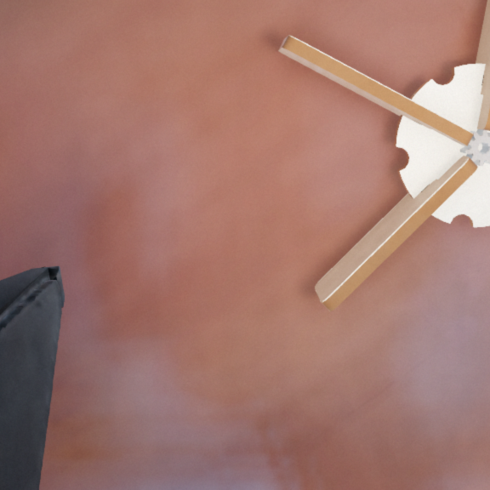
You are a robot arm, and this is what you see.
> Which way, and how far, should the hand shift sideways to be centered on the partly assembled paddle wheel @ (x=470, y=153) (millimetres)? Answer in JSON. Use signs: + is right.
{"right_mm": 27}
> Which way, and how far, should the hand shift sideways to be centered on pixel (x=424, y=146) (millimetres)? Answer in JSON. Positive means right.
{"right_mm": 20}
> Robot, how far forward along the approach axis is the partly assembled paddle wheel @ (x=470, y=153) from your fingertips (millimetres)? Answer in JSON.
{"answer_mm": 42}
